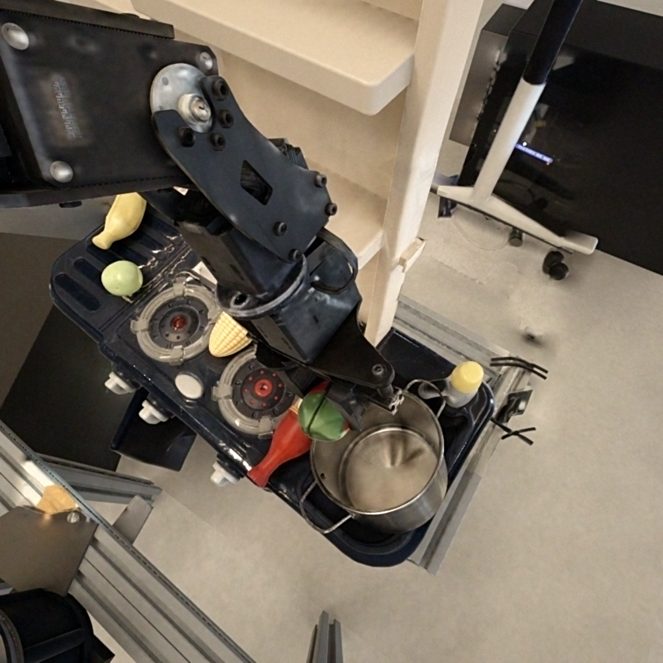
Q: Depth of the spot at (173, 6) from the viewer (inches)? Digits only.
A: 6.3
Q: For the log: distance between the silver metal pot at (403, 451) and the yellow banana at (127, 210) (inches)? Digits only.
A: 14.7
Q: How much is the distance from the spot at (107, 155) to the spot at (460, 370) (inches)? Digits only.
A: 10.6
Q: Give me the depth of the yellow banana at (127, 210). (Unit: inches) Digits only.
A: 16.0
